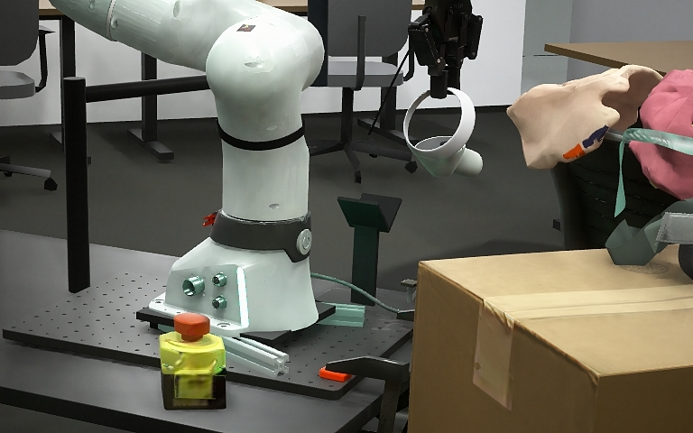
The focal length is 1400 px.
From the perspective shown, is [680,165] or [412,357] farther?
[680,165]

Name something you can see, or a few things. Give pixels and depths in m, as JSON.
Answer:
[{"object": "peach cloth", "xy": [553, 138], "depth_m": 1.838}, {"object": "headset", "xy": [628, 247], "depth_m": 1.466}, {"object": "emergency stop button", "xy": [191, 362], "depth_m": 1.580}, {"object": "controller", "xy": [454, 149], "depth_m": 1.747}]

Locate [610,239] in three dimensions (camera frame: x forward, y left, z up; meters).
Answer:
(1.478, -0.279, -0.024)

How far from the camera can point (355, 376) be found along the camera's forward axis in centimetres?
168.5

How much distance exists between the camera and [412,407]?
1472 millimetres

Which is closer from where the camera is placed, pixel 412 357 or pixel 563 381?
pixel 563 381

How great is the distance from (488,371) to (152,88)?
0.91m

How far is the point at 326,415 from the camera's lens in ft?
5.23

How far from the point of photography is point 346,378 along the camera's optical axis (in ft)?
5.47

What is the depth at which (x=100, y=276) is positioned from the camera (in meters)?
2.11

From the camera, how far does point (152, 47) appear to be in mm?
1715

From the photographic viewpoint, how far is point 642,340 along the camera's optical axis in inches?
48.21

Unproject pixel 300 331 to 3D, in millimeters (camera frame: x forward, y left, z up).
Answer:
(1778, 58, -147)

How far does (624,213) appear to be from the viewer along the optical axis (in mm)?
1929

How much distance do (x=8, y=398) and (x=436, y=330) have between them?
1.815 ft

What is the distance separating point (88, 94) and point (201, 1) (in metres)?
0.33

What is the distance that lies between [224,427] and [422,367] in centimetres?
25.2

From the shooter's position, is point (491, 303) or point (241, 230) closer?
point (491, 303)
